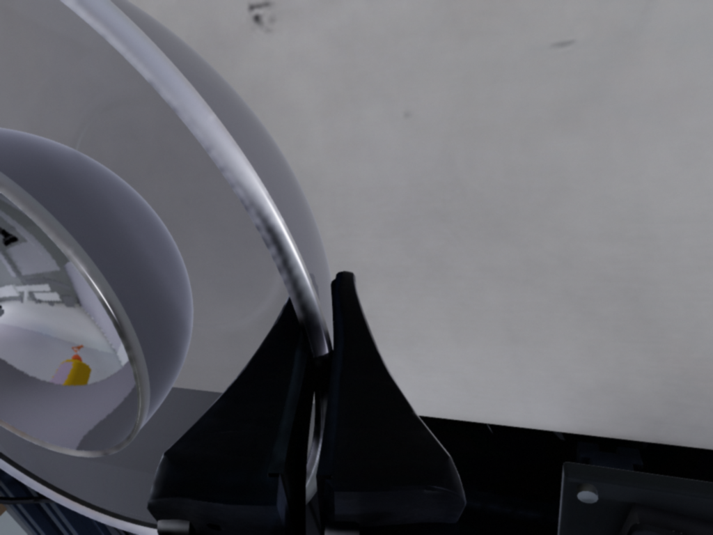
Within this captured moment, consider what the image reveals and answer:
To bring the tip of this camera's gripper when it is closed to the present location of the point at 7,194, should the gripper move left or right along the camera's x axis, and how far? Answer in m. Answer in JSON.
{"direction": "left", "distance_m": 0.086}

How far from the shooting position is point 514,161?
0.566 ft

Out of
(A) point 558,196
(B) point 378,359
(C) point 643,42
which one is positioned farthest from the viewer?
(A) point 558,196

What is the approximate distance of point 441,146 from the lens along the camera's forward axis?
0.178 metres

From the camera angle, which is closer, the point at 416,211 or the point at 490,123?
the point at 490,123

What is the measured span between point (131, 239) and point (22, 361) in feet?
0.405

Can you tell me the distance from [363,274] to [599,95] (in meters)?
0.125

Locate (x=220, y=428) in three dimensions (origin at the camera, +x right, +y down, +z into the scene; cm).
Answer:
(-2.5, 3.0, 8.0)

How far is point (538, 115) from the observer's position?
16.2cm

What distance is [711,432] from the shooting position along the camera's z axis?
8.15 inches

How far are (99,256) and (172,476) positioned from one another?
0.085 metres

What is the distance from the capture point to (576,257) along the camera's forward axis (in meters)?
0.184

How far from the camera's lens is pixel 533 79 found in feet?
0.513

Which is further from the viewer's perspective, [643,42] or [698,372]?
[698,372]

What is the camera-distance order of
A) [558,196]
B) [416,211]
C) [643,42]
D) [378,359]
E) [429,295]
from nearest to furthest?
[378,359]
[643,42]
[558,196]
[416,211]
[429,295]

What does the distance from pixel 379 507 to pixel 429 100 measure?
0.147m

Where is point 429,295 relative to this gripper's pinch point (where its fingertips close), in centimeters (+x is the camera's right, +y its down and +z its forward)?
(4.6, 0.5, 8.2)

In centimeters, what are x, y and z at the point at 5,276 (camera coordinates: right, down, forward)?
(-16.8, 0.4, 20.8)

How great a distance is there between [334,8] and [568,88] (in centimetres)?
9.1

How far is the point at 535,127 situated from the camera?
0.164m

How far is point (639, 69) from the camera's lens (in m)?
0.146

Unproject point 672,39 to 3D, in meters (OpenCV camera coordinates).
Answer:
(0.102, -0.073, 0.139)

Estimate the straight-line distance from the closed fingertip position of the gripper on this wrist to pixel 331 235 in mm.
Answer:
86

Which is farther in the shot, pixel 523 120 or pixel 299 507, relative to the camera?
pixel 523 120

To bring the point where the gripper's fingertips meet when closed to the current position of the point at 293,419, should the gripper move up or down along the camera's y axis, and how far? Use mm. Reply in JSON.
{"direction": "down", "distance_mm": 20}

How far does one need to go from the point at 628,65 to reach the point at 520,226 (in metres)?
0.067

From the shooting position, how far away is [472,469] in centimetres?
31.0
